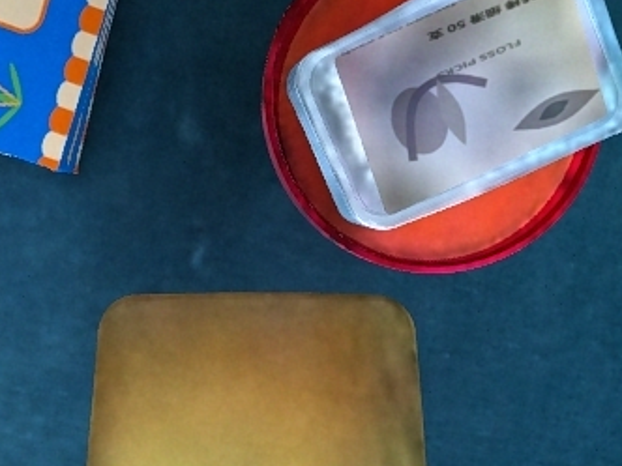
How far does the camera sit from pixel [27, 450]? (Unit: inches) Just the number. Answer: 12.2
Tell me if pixel [238, 225] is beyond 25 in from the camera. Answer yes or no. Answer: no
Camera distance of pixel [579, 264]? (Unit: inches) Just the number. Answer: 13.7
I wonder if pixel [547, 212] is further away from the camera than pixel [461, 298]. Answer yes or no. Answer: no
how far is pixel [579, 264] from pixel [476, 442] in real life
(Unit: inches) Just the number. Answer: 4.5
At what distance from the camera does pixel [476, 442] appear? (Unit: inches) Just the number. Answer: 13.7
Could you work out the distance between pixel [238, 225] and pixel [461, 298]? (Unit: inches) Just the number. Answer: 5.1
